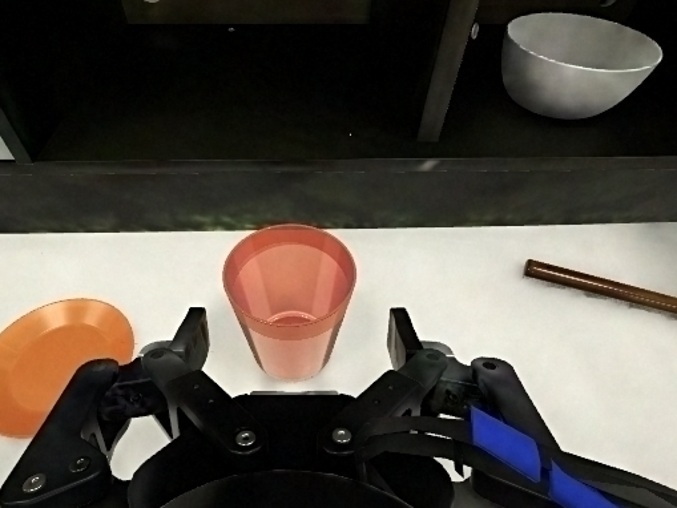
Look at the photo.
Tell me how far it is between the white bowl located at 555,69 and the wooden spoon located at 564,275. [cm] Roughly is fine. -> 16 cm
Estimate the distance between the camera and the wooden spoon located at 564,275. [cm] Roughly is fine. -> 34 cm
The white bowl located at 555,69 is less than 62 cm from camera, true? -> yes
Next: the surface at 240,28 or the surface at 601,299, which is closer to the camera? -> the surface at 601,299
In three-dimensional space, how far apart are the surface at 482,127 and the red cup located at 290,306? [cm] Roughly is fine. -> 22 cm
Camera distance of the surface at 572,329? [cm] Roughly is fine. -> 32 cm
